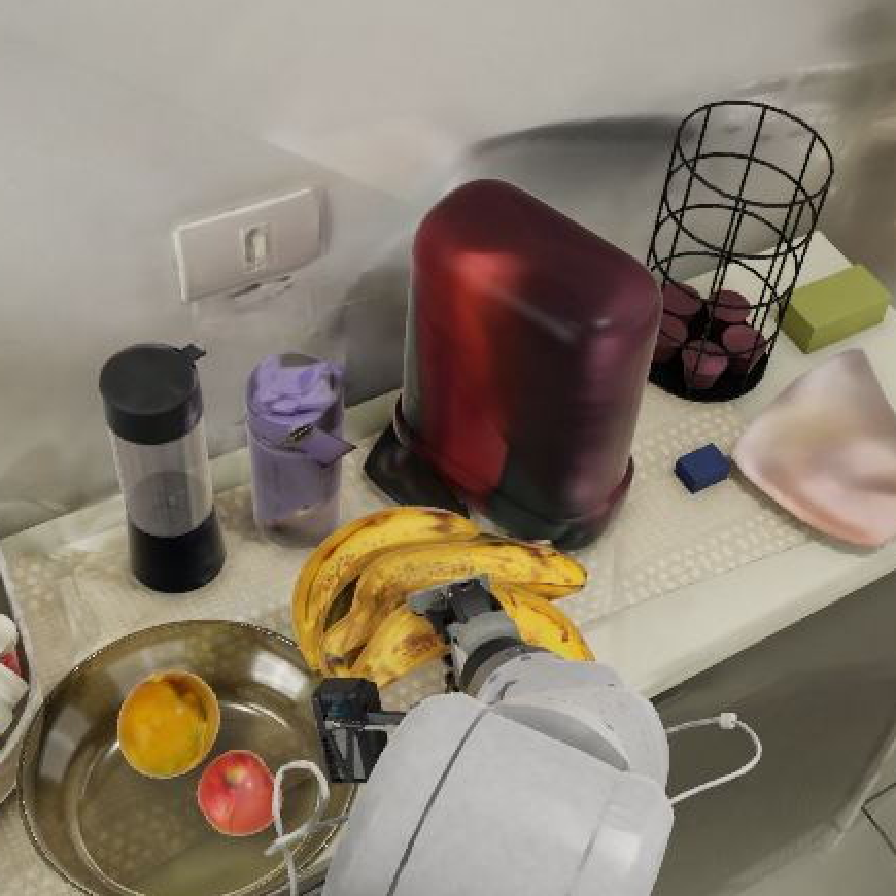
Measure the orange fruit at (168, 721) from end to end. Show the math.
True span ≈ 8.0 cm
Endpoints: (168, 671), (168, 776)
Apparent span = 776 − 671 = 105 px
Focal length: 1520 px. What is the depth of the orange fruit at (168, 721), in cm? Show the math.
Depth = focal length × true span / apparent span = 1520 × 8.0 / 105 = 115.8 cm
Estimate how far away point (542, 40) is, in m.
1.27
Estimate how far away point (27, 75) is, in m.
1.01
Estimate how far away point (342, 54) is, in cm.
115.9
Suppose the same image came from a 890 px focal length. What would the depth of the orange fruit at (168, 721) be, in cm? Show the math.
Depth = focal length × true span / apparent span = 890 × 8.0 / 105 = 67.8 cm
